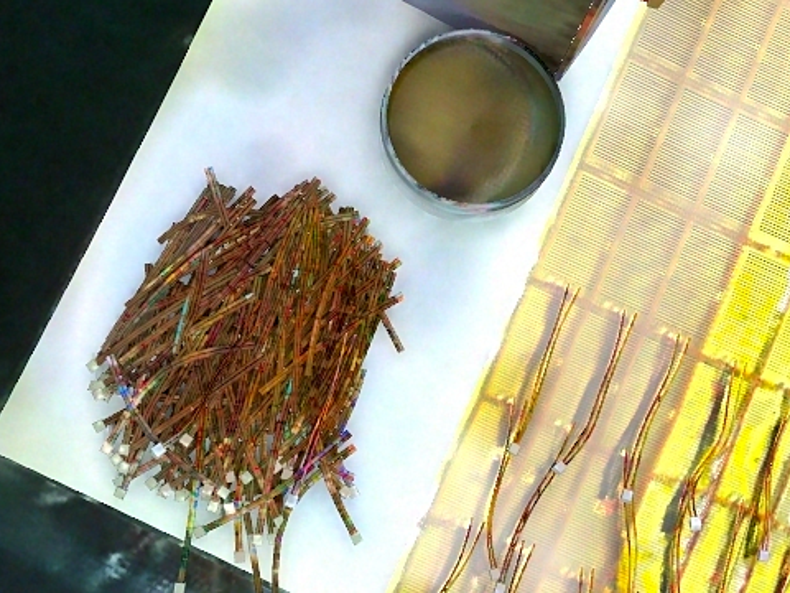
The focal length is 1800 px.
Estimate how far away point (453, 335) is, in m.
0.697
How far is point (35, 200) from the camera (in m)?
0.690
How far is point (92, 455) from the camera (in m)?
0.677
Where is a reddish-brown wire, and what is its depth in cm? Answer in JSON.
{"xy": [158, 450], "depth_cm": 65.9}
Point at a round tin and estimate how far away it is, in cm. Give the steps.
Pixel: (466, 144)
Opposite edges: (472, 29), (472, 222)
Size in the image = 222 − 29 = 193 px
Real size ≈ 7.4 cm
Depth = focal length × real size / size in the image = 1800 × 7.4 / 193 = 69.0 cm
